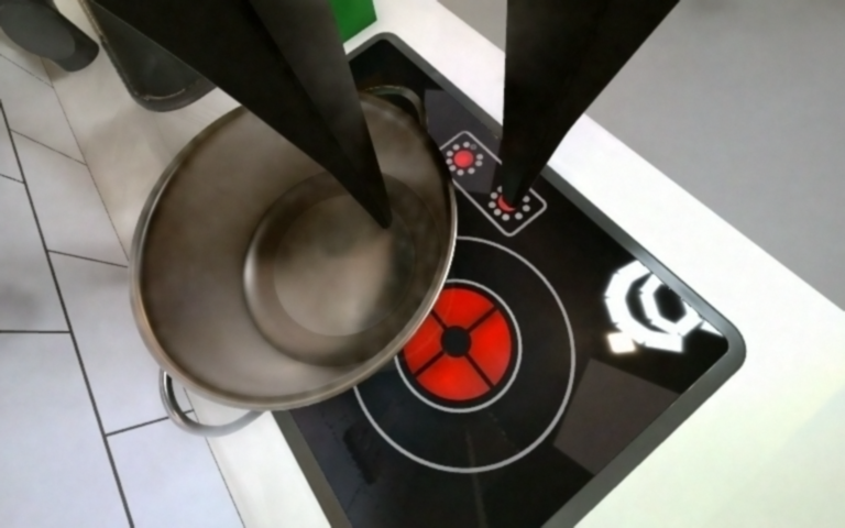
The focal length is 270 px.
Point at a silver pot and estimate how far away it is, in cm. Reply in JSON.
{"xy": [209, 267], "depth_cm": 12.5}
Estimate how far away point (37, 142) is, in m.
0.167
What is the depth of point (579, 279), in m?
0.129
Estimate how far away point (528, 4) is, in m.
0.066
